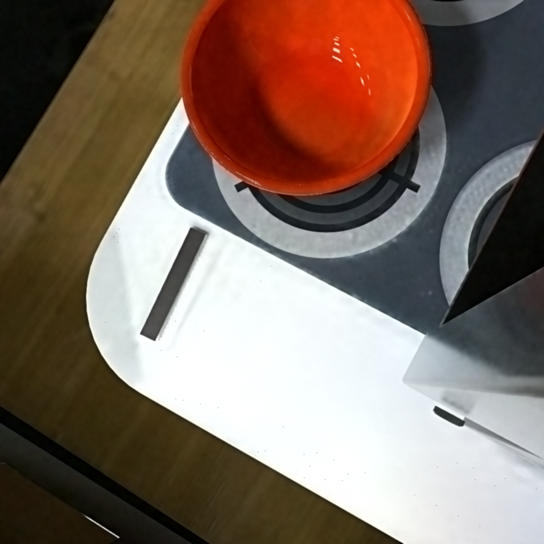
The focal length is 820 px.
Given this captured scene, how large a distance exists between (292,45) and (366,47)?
3.7 cm

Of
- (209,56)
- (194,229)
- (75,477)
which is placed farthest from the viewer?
(75,477)

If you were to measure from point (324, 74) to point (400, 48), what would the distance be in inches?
1.80

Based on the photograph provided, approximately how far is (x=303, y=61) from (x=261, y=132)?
42mm

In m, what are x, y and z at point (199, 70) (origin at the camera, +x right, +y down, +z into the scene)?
(-0.033, -0.092, 0.375)

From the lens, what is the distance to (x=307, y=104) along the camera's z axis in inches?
16.06

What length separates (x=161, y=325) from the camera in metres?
0.40

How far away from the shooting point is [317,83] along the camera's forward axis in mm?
409

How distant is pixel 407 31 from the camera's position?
363mm

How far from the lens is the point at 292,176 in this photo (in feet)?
1.28

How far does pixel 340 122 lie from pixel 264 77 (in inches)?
1.76

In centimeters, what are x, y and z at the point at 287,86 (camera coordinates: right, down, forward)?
(0.8, -9.3, 41.0)

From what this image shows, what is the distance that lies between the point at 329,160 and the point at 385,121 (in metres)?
0.03

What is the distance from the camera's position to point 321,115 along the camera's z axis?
40.7 centimetres

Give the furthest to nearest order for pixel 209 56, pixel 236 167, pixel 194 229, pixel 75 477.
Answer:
1. pixel 75 477
2. pixel 194 229
3. pixel 209 56
4. pixel 236 167

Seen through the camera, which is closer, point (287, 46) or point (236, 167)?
point (236, 167)

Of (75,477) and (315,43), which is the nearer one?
(315,43)

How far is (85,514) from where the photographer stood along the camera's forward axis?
110.0cm

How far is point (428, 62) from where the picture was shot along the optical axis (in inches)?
13.95

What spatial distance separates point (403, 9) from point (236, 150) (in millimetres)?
98

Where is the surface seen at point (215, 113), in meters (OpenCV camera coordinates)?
(-0.027, -0.075, 0.388)

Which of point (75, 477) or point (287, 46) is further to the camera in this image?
point (75, 477)

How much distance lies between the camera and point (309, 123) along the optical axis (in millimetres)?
407
